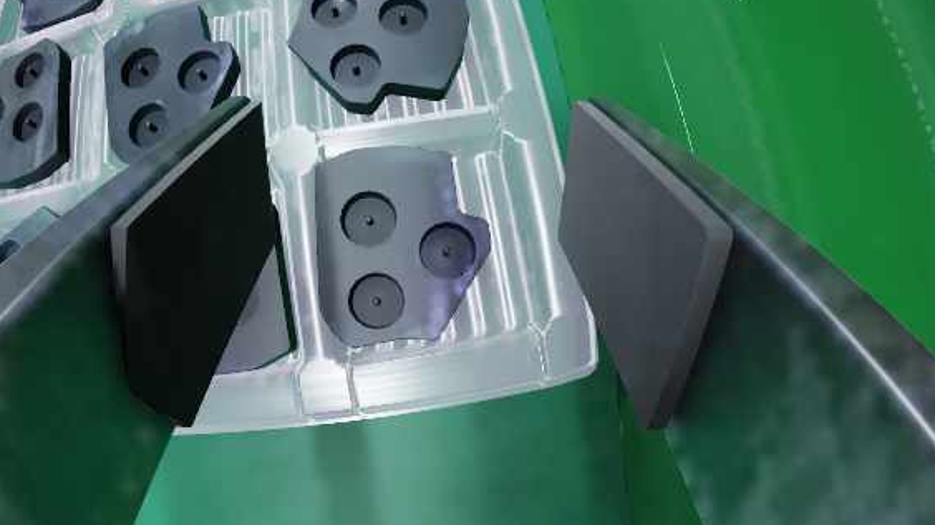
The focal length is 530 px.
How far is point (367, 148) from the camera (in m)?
0.128
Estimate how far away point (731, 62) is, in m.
0.149
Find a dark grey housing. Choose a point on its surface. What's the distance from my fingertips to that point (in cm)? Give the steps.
Where the fingertips would meet: pixel (419, 171), depth ≈ 9.8 cm
Dark grey housing: pixel (377, 199), depth ≈ 12.9 cm
Forward = object depth - fingertip depth = 12.9 - 9.8 = 3.1 cm
Right of the fingertips ≈ -1.0 cm
Down from the fingertips ≈ 0.4 cm
Total distance = √(forward² + right² + down²) = √(3.1² + (-1.0)² + 0.4²) = 3.3 cm
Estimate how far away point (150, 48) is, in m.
0.136
